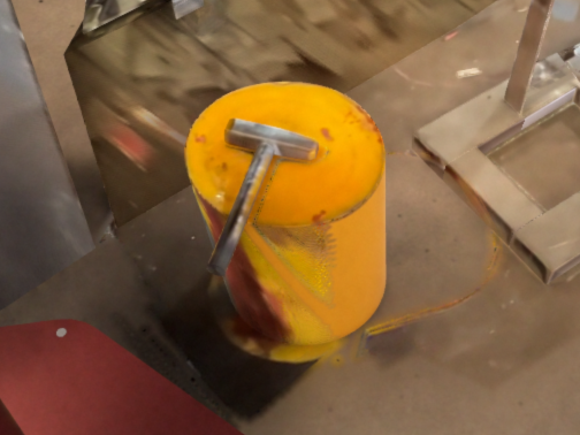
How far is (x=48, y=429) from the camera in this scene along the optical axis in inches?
39.40

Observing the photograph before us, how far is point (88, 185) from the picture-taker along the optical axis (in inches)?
63.66

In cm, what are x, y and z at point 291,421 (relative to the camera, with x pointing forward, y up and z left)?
(132.9, -31.9, -0.3)

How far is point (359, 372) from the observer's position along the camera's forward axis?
1.38m

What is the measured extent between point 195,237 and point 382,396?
0.45m

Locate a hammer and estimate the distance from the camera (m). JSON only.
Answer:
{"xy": [218, 264], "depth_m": 1.053}

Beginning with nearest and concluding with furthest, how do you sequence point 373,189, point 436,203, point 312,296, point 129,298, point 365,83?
point 373,189, point 312,296, point 129,298, point 436,203, point 365,83

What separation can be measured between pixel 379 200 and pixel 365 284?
0.18 m

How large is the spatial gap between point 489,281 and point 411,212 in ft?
0.65

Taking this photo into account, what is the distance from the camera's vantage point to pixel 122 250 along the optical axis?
1528mm

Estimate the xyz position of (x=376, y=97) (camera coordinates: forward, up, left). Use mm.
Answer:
(1746, 250, -181)

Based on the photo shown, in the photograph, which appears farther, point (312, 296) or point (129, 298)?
point (129, 298)

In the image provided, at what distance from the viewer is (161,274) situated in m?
1.50

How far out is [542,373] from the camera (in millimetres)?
1367

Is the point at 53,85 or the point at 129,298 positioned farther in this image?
the point at 53,85

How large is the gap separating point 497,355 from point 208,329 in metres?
0.48

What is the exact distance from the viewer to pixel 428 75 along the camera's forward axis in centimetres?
178.3

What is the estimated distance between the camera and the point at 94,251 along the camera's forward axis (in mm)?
1528
